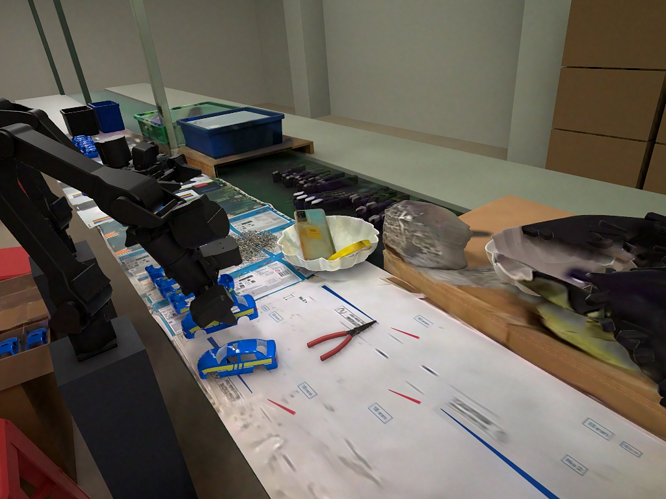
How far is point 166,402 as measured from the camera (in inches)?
64.22

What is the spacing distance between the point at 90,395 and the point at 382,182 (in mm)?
1043

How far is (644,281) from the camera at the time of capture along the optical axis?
0.57 meters

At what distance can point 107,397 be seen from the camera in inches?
30.18

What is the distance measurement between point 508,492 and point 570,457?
9.8 cm

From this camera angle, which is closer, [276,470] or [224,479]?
[276,470]

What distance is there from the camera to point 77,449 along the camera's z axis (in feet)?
4.83

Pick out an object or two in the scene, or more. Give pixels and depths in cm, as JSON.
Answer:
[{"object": "blue bin", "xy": [246, 136], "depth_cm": 169.7}, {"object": "wooden board", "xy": [203, 164], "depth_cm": 164.0}]

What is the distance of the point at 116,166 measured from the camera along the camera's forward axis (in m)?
1.01

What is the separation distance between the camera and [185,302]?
0.88m

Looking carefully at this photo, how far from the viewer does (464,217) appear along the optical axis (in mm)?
1049

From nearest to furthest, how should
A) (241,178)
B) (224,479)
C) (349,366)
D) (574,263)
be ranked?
(349,366)
(574,263)
(224,479)
(241,178)

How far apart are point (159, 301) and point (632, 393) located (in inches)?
32.47

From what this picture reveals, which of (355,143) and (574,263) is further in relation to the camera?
(355,143)

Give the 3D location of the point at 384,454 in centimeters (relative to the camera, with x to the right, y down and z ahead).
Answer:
(6.5, 25.8, 55.1)

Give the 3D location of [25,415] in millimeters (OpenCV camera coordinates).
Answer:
(-825, 446, 1177)

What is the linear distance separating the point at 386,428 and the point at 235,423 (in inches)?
8.26

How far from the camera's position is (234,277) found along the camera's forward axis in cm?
97.3
